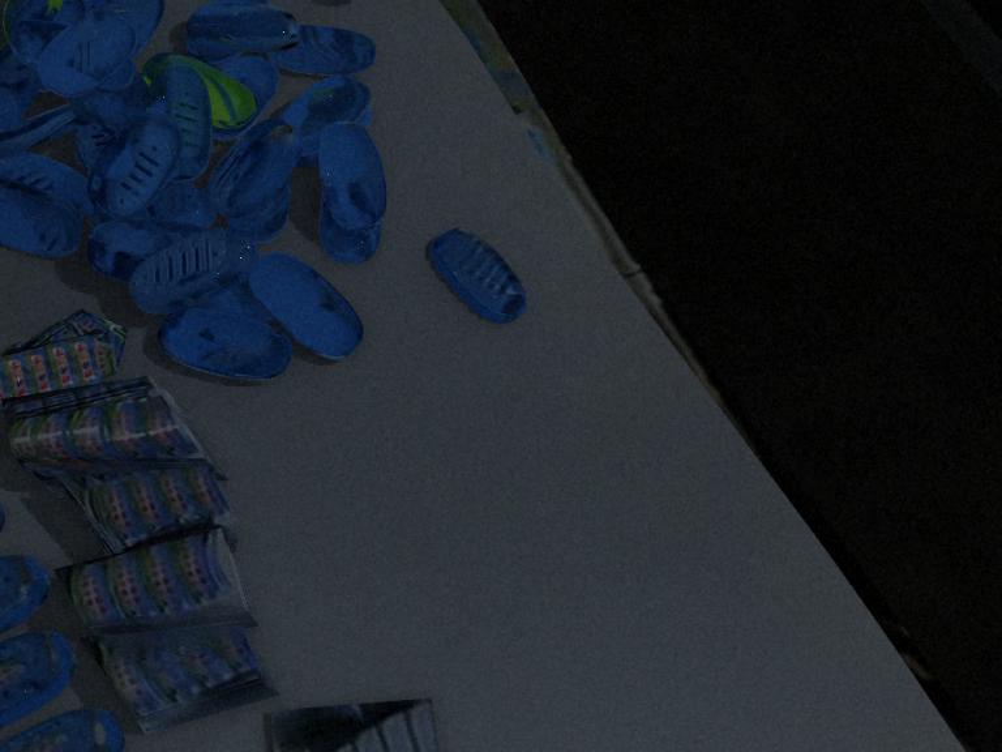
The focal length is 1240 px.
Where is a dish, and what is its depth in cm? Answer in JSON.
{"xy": [484, 283], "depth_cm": 114.1}
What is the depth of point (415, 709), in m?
0.930
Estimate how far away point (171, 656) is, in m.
0.888
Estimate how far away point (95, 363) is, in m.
1.041
